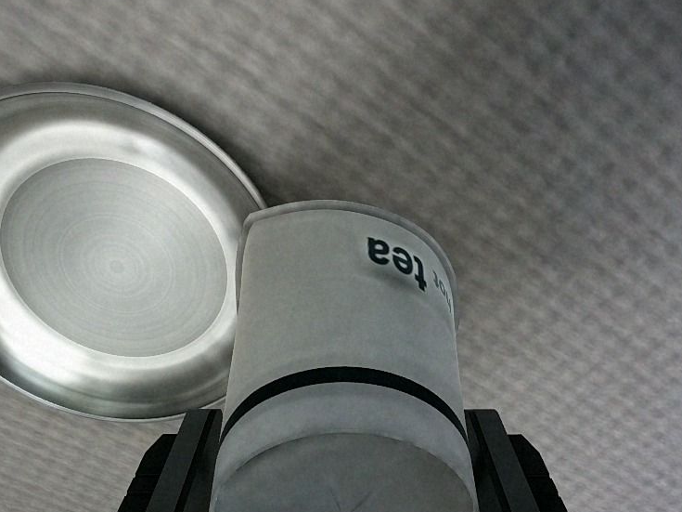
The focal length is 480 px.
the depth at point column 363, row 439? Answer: Close to 81 millimeters.
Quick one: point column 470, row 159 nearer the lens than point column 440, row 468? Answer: No.
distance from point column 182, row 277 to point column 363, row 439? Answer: That's roughly 128 millimeters.
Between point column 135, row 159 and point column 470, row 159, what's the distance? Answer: It's about 118 millimeters.
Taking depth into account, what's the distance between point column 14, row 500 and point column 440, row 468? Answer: The distance is about 264 millimeters.
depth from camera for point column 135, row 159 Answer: Roughly 166 millimeters.
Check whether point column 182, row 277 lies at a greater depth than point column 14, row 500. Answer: No.
